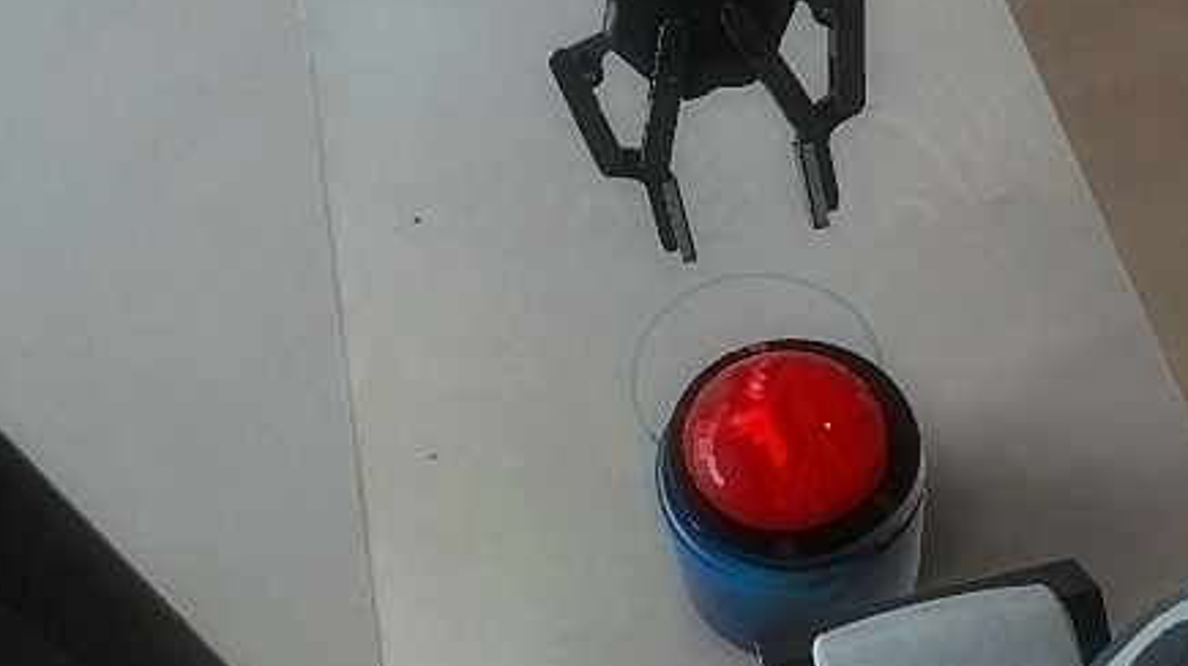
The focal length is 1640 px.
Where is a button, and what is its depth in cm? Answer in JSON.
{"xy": [782, 451], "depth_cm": 63.1}
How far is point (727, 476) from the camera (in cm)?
63.7
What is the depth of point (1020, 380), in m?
0.763
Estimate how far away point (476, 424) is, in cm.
80.8
